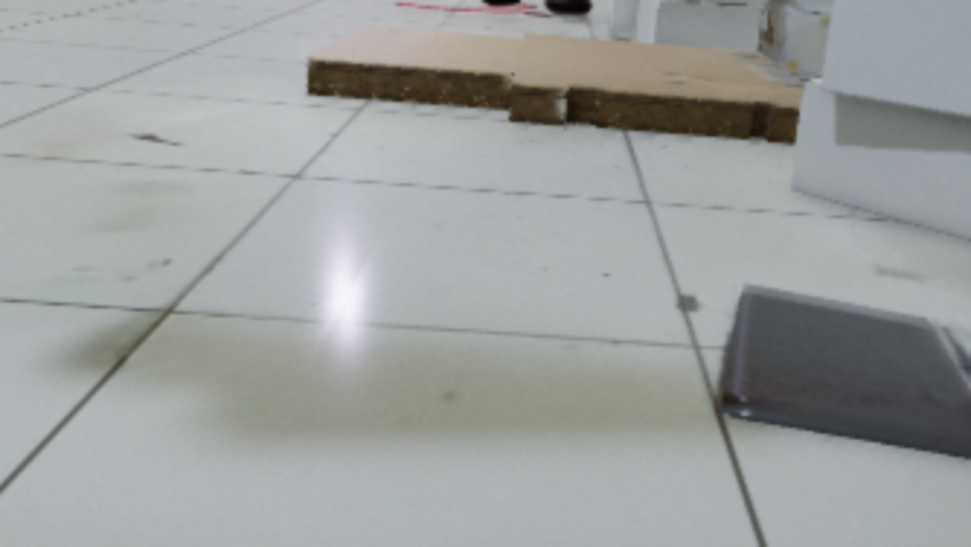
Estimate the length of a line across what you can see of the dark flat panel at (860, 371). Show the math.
Actual size ≈ 13.2 cm
Opposite edges: (730, 349), (970, 390)
Size in the image = √((970 − 730)² + (390 − 349)²) = 243 px
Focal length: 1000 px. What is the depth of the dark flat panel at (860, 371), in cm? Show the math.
Distance = focal length × actual size ÷ size in the image = 1000 × 13.2 ÷ 243 = 54.3 cm
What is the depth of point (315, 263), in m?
0.668
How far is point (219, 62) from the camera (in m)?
1.384
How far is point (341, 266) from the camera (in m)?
0.666
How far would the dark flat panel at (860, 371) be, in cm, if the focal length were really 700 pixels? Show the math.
Distance = focal length × actual size ÷ size in the image = 700 × 13.2 ÷ 243 = 38.0 cm
